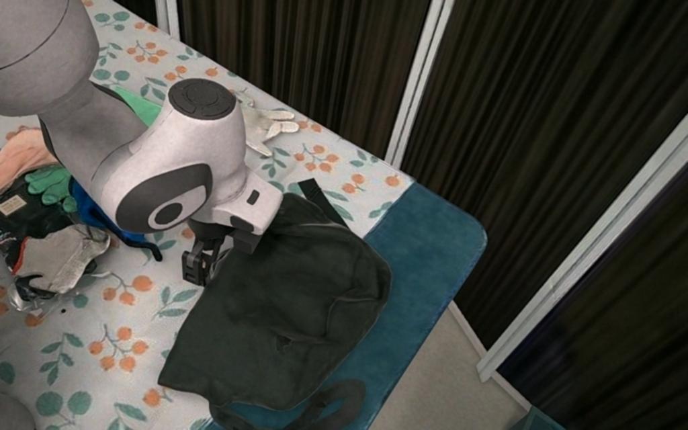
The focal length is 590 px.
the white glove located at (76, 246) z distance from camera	89 centimetres
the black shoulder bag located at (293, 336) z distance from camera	82 centimetres
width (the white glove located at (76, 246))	10 centimetres
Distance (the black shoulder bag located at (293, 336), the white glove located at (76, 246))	36 centimetres
